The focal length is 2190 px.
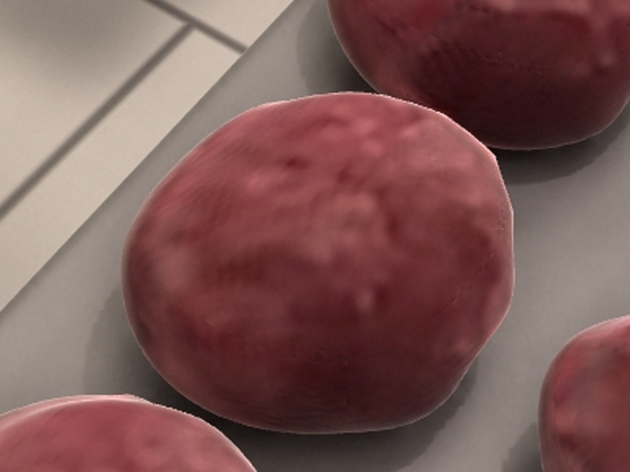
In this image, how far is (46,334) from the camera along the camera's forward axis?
1.386 feet

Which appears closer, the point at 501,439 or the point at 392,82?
the point at 501,439

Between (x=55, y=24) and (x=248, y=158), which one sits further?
(x=55, y=24)

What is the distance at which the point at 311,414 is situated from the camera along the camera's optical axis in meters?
0.391

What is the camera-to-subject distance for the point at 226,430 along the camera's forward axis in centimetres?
41.1

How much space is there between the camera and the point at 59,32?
5.440 ft

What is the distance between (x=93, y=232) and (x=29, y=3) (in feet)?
4.139

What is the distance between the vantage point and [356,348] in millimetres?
381

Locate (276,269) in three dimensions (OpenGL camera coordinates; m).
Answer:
(-0.007, -0.006, -0.380)

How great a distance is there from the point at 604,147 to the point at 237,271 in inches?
4.33

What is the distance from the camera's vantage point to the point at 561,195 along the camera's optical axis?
1.474 ft

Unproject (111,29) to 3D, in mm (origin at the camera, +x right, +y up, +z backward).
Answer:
(-155, 158, -1663)

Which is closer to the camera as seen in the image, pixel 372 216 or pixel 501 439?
pixel 372 216

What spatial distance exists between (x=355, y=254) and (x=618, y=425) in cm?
5.4

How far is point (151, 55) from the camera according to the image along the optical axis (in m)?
1.649

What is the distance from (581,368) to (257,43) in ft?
0.423

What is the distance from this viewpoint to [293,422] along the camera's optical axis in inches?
15.53
